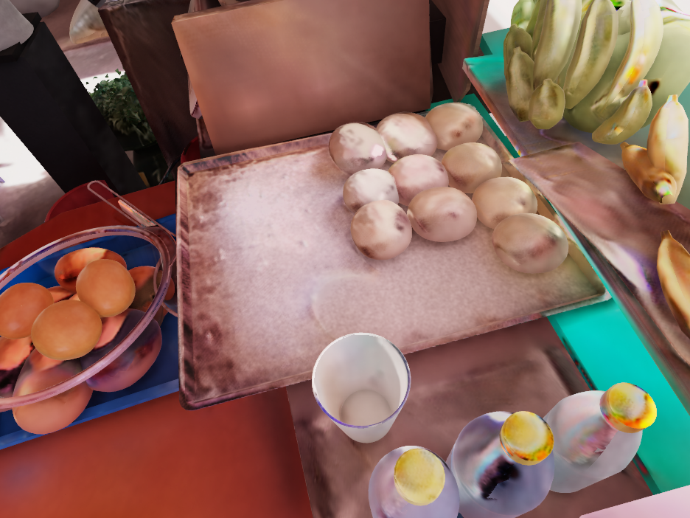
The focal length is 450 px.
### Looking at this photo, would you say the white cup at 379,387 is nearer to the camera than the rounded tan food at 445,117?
yes

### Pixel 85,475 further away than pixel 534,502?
yes

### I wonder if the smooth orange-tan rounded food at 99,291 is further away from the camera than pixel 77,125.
no

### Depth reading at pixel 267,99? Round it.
approximately 0.64 m

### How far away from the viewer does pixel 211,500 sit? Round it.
approximately 0.50 m

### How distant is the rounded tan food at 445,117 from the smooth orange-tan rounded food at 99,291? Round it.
approximately 0.49 m

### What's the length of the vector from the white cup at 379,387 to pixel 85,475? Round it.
approximately 0.37 m

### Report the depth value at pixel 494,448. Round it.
approximately 0.29 m

